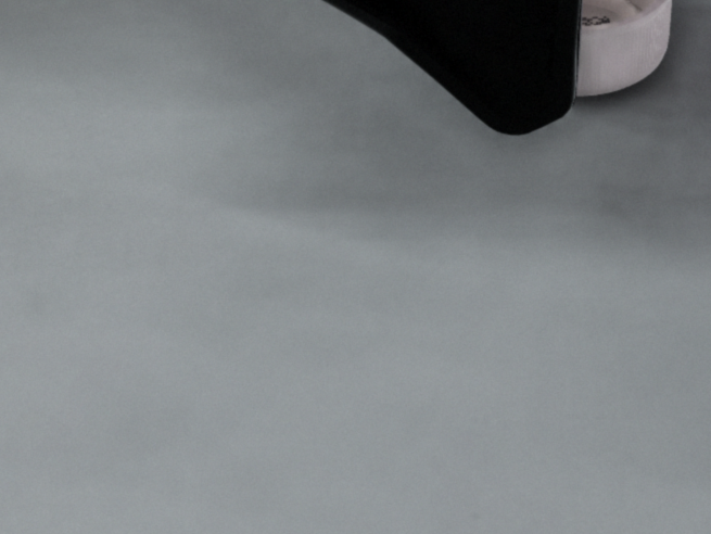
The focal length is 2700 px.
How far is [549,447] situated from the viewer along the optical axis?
0.369 metres

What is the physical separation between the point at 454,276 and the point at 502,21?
3.8 centimetres

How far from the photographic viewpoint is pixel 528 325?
1.270 ft

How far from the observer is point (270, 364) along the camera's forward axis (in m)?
0.383

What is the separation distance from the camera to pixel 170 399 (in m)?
0.378

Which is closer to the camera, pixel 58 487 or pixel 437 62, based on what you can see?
pixel 58 487

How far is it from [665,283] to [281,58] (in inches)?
3.18

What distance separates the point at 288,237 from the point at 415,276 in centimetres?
2.1

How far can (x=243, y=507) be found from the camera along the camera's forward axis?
1.187 ft

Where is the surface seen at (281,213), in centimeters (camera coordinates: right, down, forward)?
(-1.1, -0.8, 40.8)

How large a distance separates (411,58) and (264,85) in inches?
1.81

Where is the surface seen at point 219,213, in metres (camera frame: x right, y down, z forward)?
(-0.021, -0.008, 0.408)

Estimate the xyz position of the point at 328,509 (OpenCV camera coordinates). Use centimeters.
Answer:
(-0.4, 3.2, 36.1)

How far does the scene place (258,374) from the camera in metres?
0.381

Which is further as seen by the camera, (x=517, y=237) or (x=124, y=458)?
(x=517, y=237)

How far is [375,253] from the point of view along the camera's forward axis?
0.400 metres

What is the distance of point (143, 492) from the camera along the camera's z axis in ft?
1.196

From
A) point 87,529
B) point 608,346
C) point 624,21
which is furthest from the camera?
point 624,21

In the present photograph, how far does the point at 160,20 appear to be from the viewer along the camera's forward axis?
446mm

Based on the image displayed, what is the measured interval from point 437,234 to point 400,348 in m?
0.025

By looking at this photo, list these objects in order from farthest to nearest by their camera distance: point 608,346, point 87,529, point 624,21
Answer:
1. point 624,21
2. point 608,346
3. point 87,529

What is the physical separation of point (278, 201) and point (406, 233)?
0.021 meters
